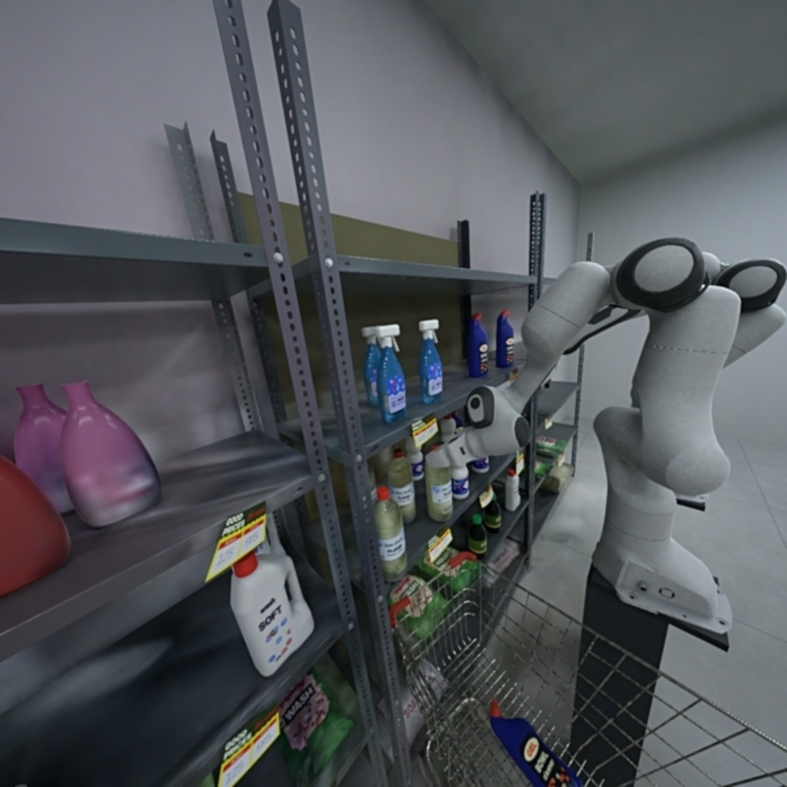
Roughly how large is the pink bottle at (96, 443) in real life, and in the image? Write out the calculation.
Actual size ≈ 21.9 cm
Edge pixels: (72, 382), (127, 518)
Size in the image = √((127 − 72)² + (518 − 382)²) = 147 px
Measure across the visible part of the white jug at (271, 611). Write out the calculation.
Actual size ≈ 13.6 cm
Edge pixels: (238, 624), (304, 600)
Size in the image = √((304 − 238)² + (624 − 600)²) = 70 px
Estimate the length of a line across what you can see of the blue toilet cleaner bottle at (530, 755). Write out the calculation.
Actual size ≈ 8.3 cm
Edge pixels: (518, 767), (544, 743)
Size in the image = √((544 − 518)² + (767 − 743)²) = 35 px
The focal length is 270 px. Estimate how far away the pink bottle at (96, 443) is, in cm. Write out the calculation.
Depth = focal length × actual size / size in the image = 270 × 21.9 / 147 = 40.2 cm
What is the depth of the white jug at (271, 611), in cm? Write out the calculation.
Depth = focal length × actual size / size in the image = 270 × 13.6 / 70 = 52.5 cm
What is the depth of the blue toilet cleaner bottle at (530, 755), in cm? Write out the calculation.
Depth = focal length × actual size / size in the image = 270 × 8.3 / 35 = 64.0 cm
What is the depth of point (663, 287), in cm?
42.3
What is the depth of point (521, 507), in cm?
143.6
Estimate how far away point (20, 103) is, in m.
0.476
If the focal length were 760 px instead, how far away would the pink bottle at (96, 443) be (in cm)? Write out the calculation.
Depth = focal length × actual size / size in the image = 760 × 21.9 / 147 = 113.2 cm
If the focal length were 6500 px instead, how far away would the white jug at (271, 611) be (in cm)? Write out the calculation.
Depth = focal length × actual size / size in the image = 6500 × 13.6 / 70 = 1262.9 cm
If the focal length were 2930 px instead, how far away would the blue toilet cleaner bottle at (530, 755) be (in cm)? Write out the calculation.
Depth = focal length × actual size / size in the image = 2930 × 8.3 / 35 = 694.8 cm
